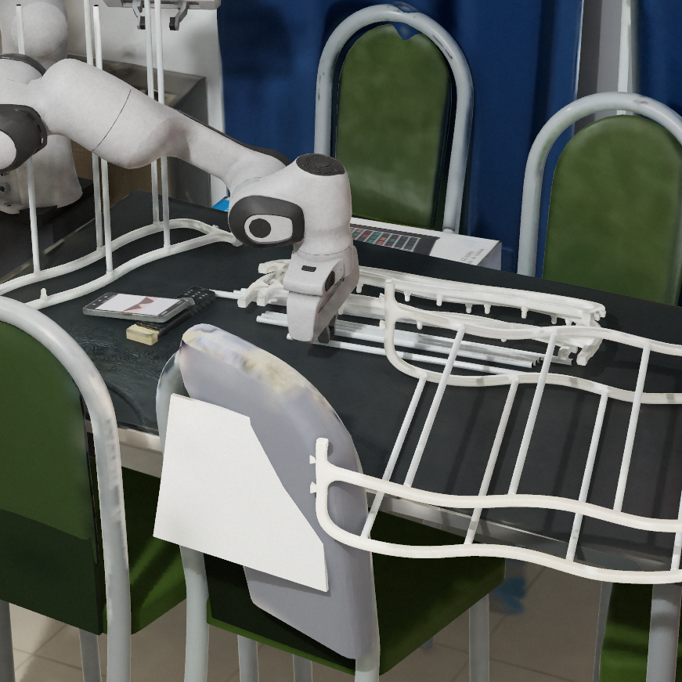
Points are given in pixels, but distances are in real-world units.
As the crow flies, pixel (204, 566) to pixel (586, 135) is 1.07 metres.
Pixel (154, 225) is at a depth of 3.71 metres.
From the look of it, pixel (361, 348) is 3.31 metres from the camera.
The distance from the camera to pixel (532, 306) is 3.33 metres.
